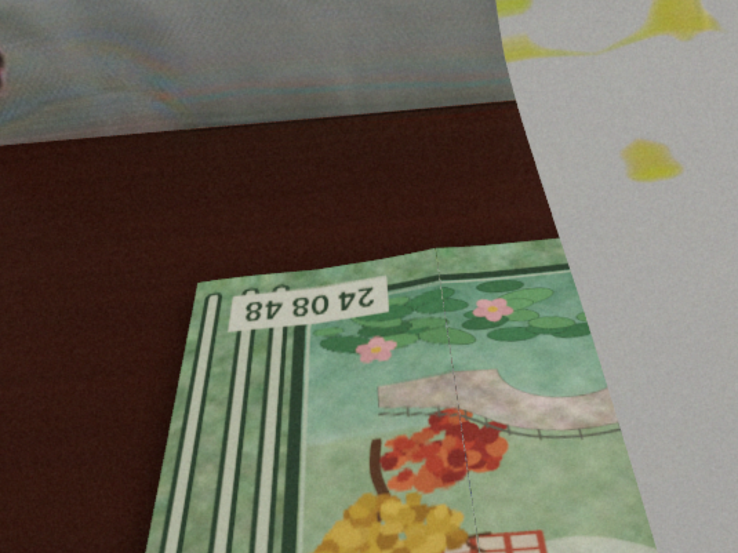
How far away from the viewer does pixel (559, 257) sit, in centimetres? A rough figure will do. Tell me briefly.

In camera coordinates, pixel (559, 257) has a depth of 33 cm.

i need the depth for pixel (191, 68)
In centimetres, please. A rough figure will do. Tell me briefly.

The estimated depth of pixel (191, 68) from the camera is 45 cm.

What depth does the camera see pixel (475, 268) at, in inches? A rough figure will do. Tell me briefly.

The estimated depth of pixel (475, 268) from the camera is 13 in.

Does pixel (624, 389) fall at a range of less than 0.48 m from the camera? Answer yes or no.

yes

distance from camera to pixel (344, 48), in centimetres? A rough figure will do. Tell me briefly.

In camera coordinates, pixel (344, 48) has a depth of 45 cm.

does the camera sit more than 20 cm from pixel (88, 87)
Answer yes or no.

yes

